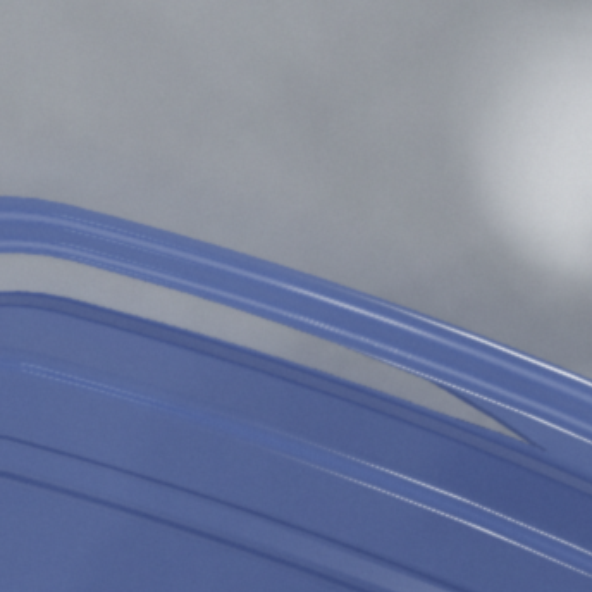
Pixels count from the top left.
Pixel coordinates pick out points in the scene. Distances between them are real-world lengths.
range the spot at pixel [231, 35] to the spot at pixel [434, 215] - 0.032 m
the spot at pixel [417, 259] camera depth - 0.166 m
the spot at pixel [119, 105] distance to camera - 0.167 m
the spot at pixel [231, 35] camera range - 0.168 m
true distance the spot at pixel [417, 259] to the spot at pixel [109, 123] - 0.040 m
the spot at pixel [155, 289] depth - 0.165 m
